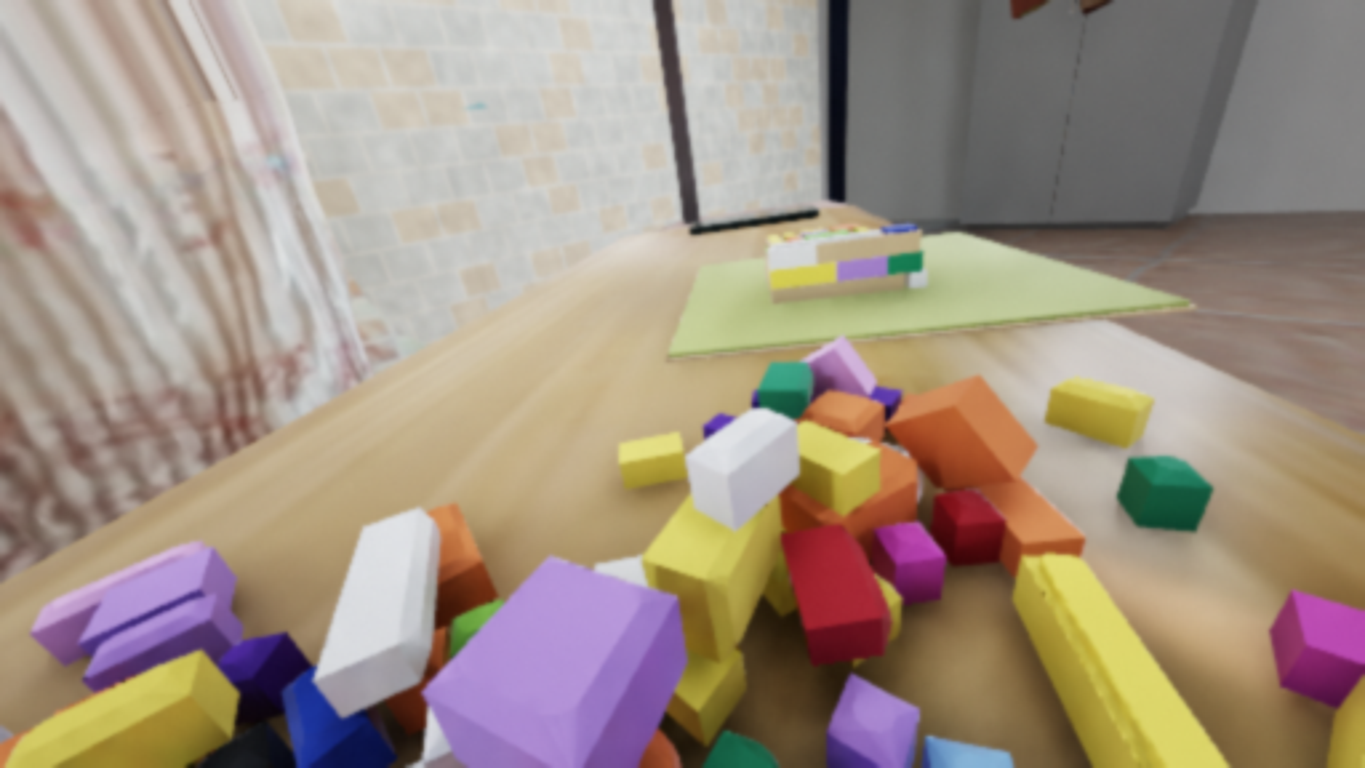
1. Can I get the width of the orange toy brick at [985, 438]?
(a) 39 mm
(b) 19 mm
b
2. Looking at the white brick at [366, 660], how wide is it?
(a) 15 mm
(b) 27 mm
a
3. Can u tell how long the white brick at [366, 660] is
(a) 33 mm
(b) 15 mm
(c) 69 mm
a
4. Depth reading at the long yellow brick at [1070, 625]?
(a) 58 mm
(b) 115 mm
a
